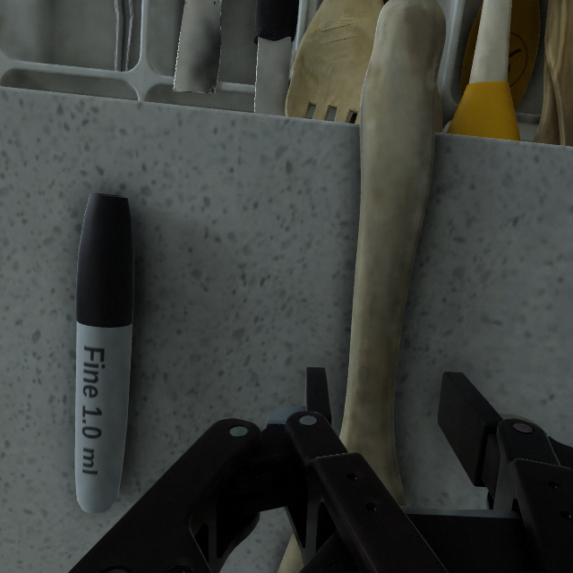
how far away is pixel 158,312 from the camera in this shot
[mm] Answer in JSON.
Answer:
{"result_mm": 191}
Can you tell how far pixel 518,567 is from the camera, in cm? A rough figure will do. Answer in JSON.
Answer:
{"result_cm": 8}
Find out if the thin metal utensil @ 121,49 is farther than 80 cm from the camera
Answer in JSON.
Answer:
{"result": false}
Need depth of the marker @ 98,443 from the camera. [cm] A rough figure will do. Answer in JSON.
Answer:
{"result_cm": 18}
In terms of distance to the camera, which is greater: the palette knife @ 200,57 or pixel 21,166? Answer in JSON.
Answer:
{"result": "palette knife @ 200,57"}
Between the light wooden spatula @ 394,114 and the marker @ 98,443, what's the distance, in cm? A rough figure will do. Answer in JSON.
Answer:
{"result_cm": 18}
